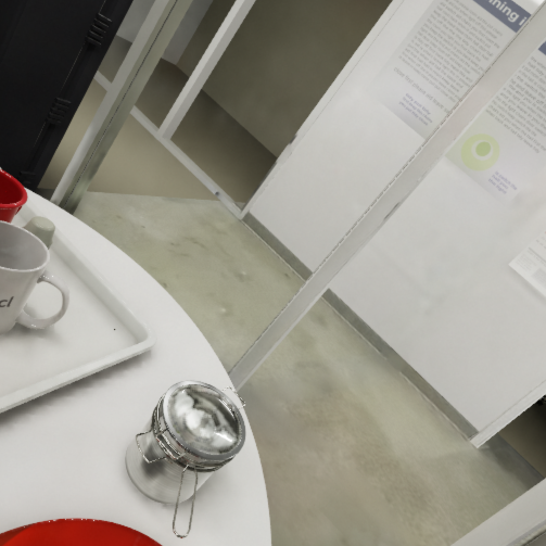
What distance is there between point (51, 510) and the white printed mug at (9, 274)? [centimeters]
=> 22.2 cm
What distance is there between point (1, 25) and point (154, 304)? [centimeters]
=> 123.6 cm
What distance is there between point (306, 494) and point (155, 400)? [centimeters]
=> 131.5 cm
What distance is there between point (104, 435) and point (520, 536)? [centimeters]
=> 120.7 cm
How far is the white printed mug at (9, 274) from where the picture was taken? [centimeters]
=> 44.7 cm
How far does point (51, 510) lie from the point of view of this shot? [centimeters]
=> 39.7 cm
is the camera less than 120 cm away from point (154, 304)
=> yes
Am I right that point (104, 435) is closer to the camera than point (520, 536), or not?
=> yes
